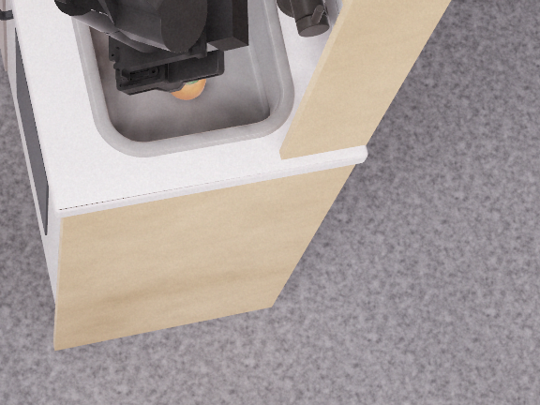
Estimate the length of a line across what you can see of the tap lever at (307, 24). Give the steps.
Actual size ≈ 2.9 cm
Edges: (296, 28), (327, 17)
Apparent size = √((327 − 296)² + (28 − 17)²) = 33 px
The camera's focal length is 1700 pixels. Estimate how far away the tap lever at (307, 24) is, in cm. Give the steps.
Distance = focal length × actual size / apparent size = 1700 × 2.9 / 33 = 149.4 cm
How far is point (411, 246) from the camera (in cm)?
219.0
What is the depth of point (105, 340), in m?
2.082
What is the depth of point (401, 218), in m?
2.198
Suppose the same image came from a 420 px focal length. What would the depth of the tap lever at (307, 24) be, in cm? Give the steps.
Distance = focal length × actual size / apparent size = 420 × 2.9 / 33 = 36.9 cm
